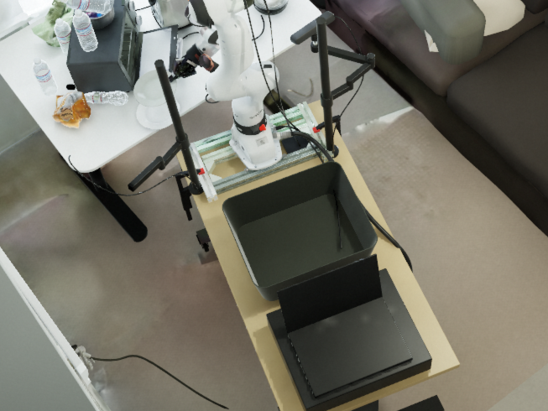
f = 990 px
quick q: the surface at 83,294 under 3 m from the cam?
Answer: no
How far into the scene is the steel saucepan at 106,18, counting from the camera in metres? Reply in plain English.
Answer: The steel saucepan at 106,18 sits 3.79 m from the camera.
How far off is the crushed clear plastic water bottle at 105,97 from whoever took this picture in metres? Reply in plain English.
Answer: The distance between the lens and the crushed clear plastic water bottle at 105,97 is 3.86 m.
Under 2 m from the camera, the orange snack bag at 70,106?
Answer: no
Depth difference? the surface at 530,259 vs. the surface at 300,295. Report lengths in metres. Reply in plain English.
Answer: Measured from the camera, the surface at 530,259 sits behind the surface at 300,295 by 1.08 m.
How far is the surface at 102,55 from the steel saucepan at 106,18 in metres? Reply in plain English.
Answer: The actual distance between the surface at 102,55 and the steel saucepan at 106,18 is close to 0.15 m.
